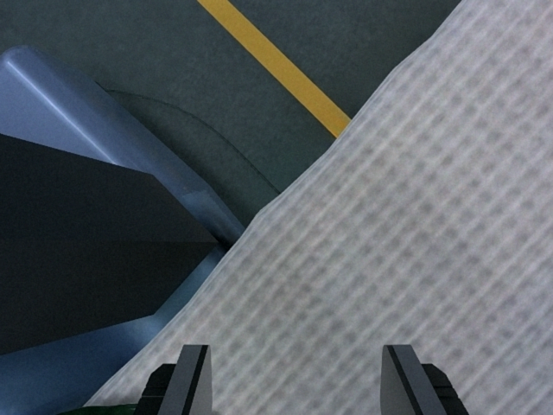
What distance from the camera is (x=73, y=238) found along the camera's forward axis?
0.43 m

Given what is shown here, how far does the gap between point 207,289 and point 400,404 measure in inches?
6.62

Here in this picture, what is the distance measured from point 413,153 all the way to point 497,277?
0.07 meters

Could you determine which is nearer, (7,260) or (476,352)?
(476,352)

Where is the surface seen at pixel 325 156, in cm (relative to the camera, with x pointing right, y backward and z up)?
(2.5, -27.5, 2.6)

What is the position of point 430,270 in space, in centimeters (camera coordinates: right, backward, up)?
(7.2, -25.2, -2.9)

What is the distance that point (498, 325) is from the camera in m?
0.24

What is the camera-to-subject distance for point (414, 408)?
0.379 ft

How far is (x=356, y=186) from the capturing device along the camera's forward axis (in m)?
0.26

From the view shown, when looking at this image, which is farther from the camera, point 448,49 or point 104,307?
point 104,307

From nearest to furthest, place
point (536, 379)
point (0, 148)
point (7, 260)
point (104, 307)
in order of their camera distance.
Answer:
point (536, 379), point (7, 260), point (0, 148), point (104, 307)

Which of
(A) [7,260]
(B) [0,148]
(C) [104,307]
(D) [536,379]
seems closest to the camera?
(D) [536,379]

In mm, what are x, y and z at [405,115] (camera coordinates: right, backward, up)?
(62, -260, 44)

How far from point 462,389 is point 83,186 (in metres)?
0.41

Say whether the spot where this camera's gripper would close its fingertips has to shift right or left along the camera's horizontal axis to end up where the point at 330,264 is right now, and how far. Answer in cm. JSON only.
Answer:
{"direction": "right", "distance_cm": 2.1}

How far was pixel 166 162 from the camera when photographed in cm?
82.9

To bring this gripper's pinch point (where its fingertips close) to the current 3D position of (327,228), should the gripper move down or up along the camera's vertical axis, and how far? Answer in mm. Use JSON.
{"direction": "up", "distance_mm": 37}

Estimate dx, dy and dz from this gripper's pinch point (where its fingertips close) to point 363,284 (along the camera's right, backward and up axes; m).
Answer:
(0.036, -0.115, 0.010)

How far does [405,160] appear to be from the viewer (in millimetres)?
258

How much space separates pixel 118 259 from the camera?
52.1 centimetres

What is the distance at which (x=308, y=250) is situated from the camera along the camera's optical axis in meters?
0.27

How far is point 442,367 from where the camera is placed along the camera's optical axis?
0.814 ft

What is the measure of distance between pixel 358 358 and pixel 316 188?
8.4cm

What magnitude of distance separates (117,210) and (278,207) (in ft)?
1.04

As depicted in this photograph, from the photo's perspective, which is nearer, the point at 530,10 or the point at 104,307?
the point at 530,10

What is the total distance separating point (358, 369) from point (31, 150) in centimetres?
39.2

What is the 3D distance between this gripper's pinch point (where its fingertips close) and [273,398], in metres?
0.13
